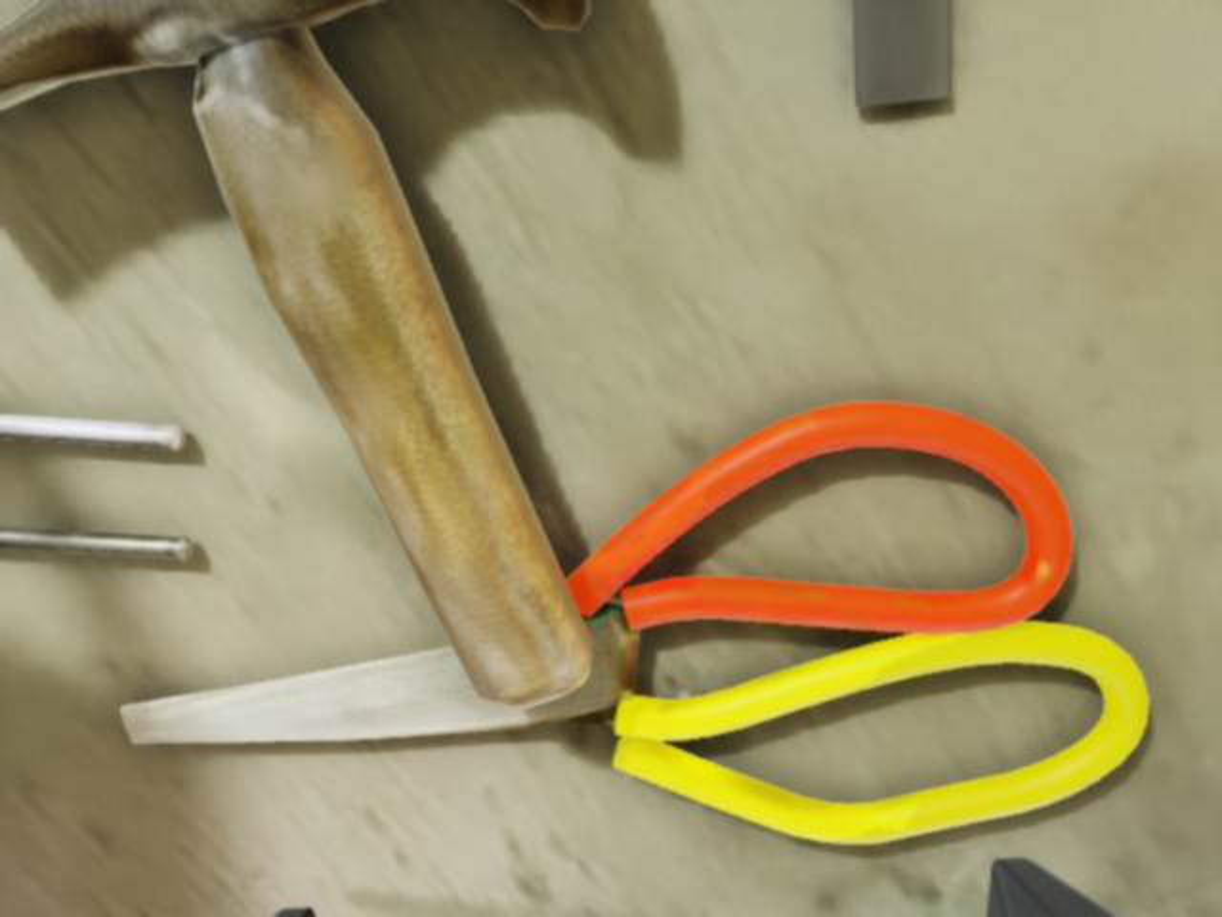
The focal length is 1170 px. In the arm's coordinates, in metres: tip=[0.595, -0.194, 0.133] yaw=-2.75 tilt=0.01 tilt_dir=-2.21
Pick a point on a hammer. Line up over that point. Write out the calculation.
Hammer: at (392, 327)
Where the gripper would land: (615, 421)
Gap right in the picture ≈ -0.038 m
Gap up in the picture ≈ 0.029 m
Picture right, in the arm's axes = (cos(yaw), sin(yaw)) = (cos(-2.75), sin(-2.75)) = (-0.924, -0.382)
Picture up, in the arm's axes = (-sin(yaw), cos(yaw)) = (0.382, -0.924)
Move = gap right * picture right + gap up * picture up = -0.038 * (-0.924, -0.382) + 0.029 * (0.382, -0.924) = (0.046, -0.012) m
New position = tip + move = (0.595, -0.194) + (0.046, -0.012) = (0.641, -0.206) m
Distance to move = sqrt(0.046^2 + (-0.012)^2) = 0.048 m
Lined up to begin with (within 0.02 m)? 0.048 >= 0.02, so no
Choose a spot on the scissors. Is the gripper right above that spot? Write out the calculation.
Scissors: at (373, 686)
Where the gripper would land: (615, 421)
Gap right in the picture ≈ -0.054 m
Gap up in the picture ≈ -0.055 m
Picture right, in the arm's axes = (cos(yaw), sin(yaw)) = (cos(-2.75), sin(-2.75)) = (-0.924, -0.382)
Picture up, in the arm's axes = (-sin(yaw), cos(yaw)) = (0.382, -0.924)
Move = gap right * picture right + gap up * picture up = -0.054 * (-0.924, -0.382) + (-0.055) * (0.382, -0.924) = (0.029, 0.071) m
New position = tip + move = (0.595, -0.194) + (0.029, 0.071) = (0.624, -0.123) m
Distance to move = sqrt(0.029^2 + 0.071^2) = 0.077 m
Lined up (within 0.02 m)? 0.077 >= 0.02, so no
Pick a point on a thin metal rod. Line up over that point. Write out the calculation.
Thin metal rod: at (16, 543)
Where the gripper would land: (615, 421)
Gap right in the picture ≈ -0.121 m
Gap up in the picture ≈ -0.018 m
Picture right, in the arm's axes = (cos(yaw), sin(yaw)) = (cos(-2.75), sin(-2.75)) = (-0.924, -0.382)
Picture up, in the arm's axes = (-sin(yaw), cos(yaw)) = (0.382, -0.924)
Move = gap right * picture right + gap up * picture up = -0.121 * (-0.924, -0.382) + (-0.018) * (0.382, -0.924) = (0.105, 0.063) m
New position = tip + move = (0.595, -0.194) + (0.105, 0.063) = (0.700, -0.131) m
Distance to move = sqrt(0.105^2 + 0.063^2) = 0.122 m
Lined up to begin with (within 0.02 m)? 0.122 >= 0.02, so no
